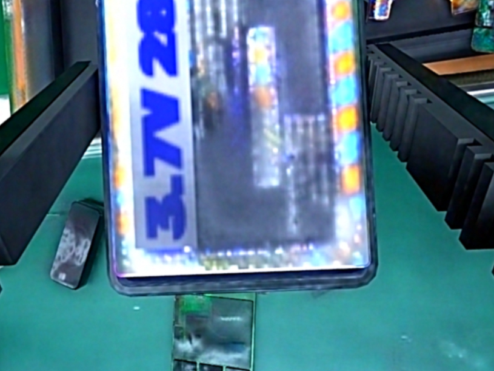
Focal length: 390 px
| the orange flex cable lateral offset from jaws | Right: 0.103m. |
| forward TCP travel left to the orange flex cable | 0.093m. |
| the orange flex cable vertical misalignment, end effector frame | Up: 0.003m. |
